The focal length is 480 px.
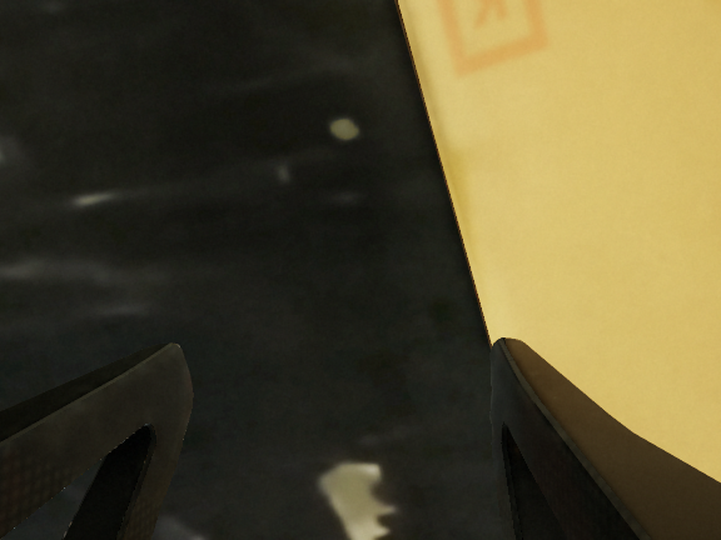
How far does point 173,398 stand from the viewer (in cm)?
8.7

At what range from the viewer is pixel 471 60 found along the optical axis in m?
0.150

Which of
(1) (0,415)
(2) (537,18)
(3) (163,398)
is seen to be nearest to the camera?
(1) (0,415)

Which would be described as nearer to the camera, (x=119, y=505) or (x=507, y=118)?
(x=119, y=505)

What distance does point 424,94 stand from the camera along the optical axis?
0.507 feet

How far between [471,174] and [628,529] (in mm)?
132

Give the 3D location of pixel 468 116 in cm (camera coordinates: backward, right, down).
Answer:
(-15.3, 3.5, -5.0)

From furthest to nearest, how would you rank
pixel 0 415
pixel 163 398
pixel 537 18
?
1. pixel 537 18
2. pixel 163 398
3. pixel 0 415

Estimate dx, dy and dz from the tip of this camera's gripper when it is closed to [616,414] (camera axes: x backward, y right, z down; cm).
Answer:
(-6.8, 9.2, 3.2)

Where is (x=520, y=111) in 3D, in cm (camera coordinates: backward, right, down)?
(-14.9, 5.1, -5.1)

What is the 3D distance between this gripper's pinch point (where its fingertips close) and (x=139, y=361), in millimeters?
33

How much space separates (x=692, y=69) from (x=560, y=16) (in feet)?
0.144

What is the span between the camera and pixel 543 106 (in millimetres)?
148

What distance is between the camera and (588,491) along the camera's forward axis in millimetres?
42

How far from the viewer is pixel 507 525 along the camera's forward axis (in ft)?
0.239

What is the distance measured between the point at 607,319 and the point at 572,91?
0.245ft

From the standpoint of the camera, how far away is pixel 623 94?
0.468ft

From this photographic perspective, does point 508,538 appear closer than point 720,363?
Yes

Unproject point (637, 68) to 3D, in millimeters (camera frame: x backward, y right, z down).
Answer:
(-141, 85, -62)

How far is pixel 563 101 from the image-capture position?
0.480ft

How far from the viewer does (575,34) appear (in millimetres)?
142

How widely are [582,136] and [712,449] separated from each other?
0.116 metres

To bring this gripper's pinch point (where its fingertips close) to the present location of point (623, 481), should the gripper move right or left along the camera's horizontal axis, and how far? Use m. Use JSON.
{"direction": "right", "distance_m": 0.027}

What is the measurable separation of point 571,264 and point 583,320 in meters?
0.020

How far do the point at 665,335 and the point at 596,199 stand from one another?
0.052 meters

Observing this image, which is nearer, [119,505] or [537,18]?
[119,505]

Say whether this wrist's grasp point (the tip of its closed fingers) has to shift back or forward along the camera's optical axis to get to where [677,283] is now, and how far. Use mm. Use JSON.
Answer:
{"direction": "forward", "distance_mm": 59}
